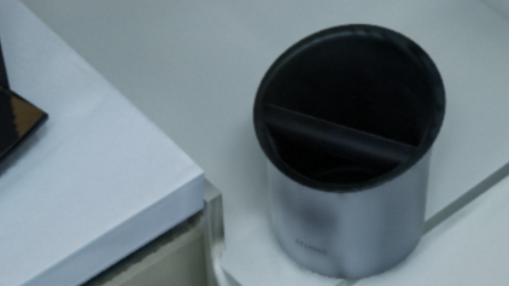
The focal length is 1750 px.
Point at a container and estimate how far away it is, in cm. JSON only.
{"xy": [337, 86], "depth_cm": 163.8}
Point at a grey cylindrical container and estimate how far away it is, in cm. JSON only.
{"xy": [310, 235], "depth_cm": 159.9}
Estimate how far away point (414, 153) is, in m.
1.533
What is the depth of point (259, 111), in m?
1.576
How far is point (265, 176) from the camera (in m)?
1.728
